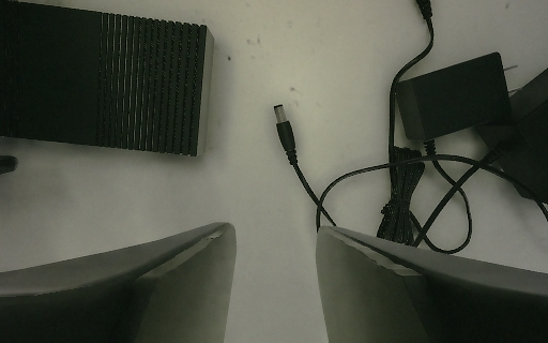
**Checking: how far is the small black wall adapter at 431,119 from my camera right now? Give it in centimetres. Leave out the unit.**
18.0

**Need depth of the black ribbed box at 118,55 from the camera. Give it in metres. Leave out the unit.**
0.167

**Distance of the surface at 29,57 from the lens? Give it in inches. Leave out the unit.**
6.5

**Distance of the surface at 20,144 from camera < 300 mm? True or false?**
true

